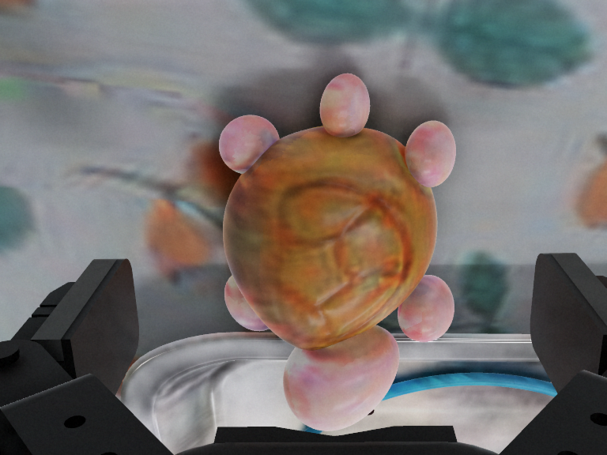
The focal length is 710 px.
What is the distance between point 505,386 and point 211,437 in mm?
100

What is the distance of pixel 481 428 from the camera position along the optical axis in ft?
0.809

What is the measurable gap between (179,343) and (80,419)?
0.349 feet

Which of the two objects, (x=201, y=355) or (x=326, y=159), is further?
(x=201, y=355)

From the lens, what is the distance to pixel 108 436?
81 millimetres

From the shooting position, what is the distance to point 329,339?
163 millimetres

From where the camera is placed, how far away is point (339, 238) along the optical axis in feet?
0.493

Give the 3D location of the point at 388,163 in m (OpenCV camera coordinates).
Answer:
(0.018, -0.014, 0.153)

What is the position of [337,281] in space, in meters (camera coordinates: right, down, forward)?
(0.007, 0.012, 0.153)

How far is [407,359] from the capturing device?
0.195m

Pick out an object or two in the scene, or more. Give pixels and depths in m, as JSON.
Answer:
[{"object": "blue ring", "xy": [438, 381], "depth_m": 0.224}, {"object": "toy turtle", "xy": [330, 242], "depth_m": 0.150}]

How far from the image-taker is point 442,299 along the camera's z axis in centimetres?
16.9

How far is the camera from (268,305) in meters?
0.159

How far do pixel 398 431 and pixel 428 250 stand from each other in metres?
0.075

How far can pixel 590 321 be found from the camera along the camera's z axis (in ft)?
0.386

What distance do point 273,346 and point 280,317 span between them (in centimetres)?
3.3

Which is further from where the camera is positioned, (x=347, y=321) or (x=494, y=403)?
(x=494, y=403)

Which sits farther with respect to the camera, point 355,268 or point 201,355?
point 201,355
